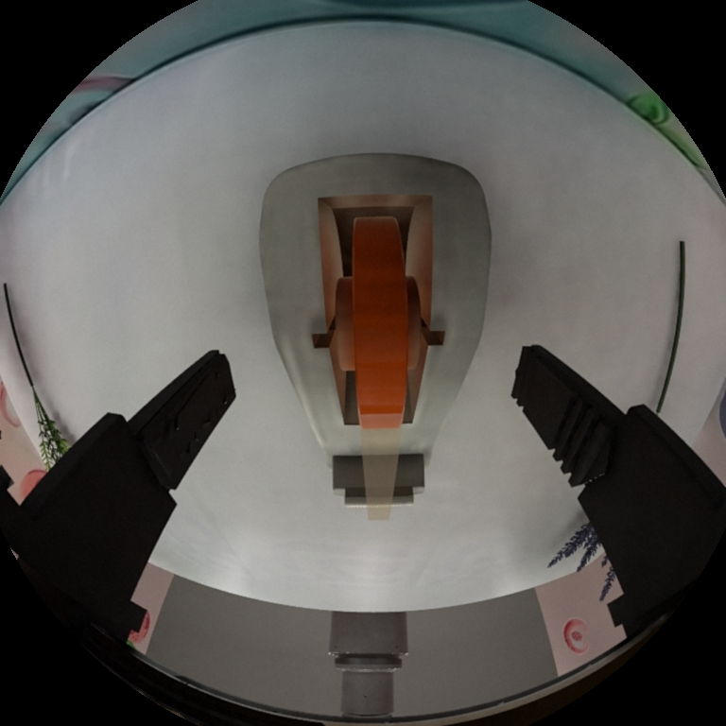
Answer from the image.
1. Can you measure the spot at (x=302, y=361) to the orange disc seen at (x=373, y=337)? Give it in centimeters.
Approx. 2.8 centimeters.
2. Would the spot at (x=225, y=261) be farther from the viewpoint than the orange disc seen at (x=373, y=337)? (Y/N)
Y.
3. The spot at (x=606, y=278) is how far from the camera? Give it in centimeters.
Approx. 9.7 centimeters.
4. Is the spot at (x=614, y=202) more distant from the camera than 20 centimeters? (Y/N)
N.
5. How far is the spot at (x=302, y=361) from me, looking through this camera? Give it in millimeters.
Approx. 68 millimeters.
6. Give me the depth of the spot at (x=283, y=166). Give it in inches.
Approx. 3.3 inches.
